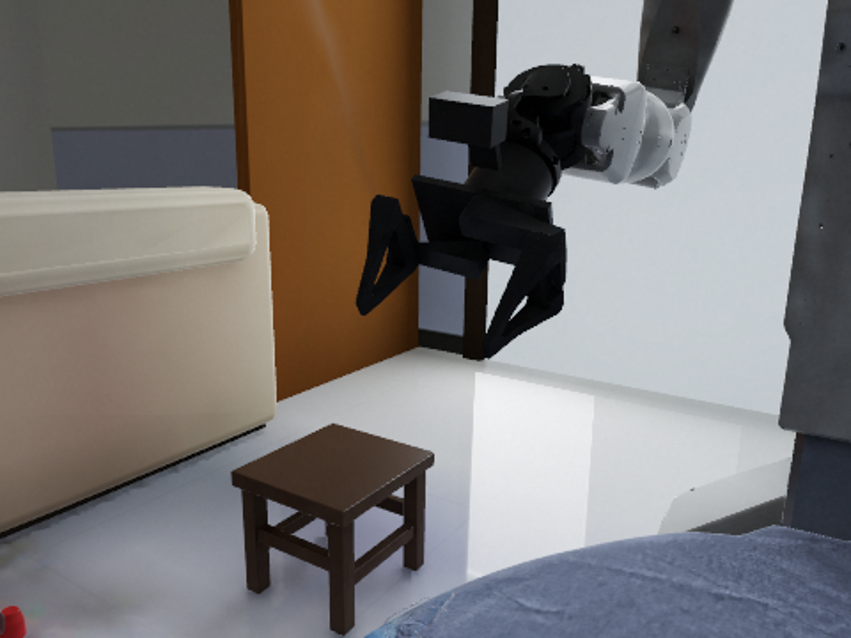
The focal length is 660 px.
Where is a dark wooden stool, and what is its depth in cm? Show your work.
Location: (362, 474)
Opposite edges: (243, 519), (425, 538)
Span in pixels = sqrt((425 - 243)^2 + (538 - 519)^2) = 183 px
Actual span ≈ 42.0 cm
Depth = focal length * actual span / span in pixels = 660 * 42.0 / 183 = 151.5 cm
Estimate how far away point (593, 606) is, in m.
0.554
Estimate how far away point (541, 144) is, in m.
0.472
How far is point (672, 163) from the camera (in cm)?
85.5
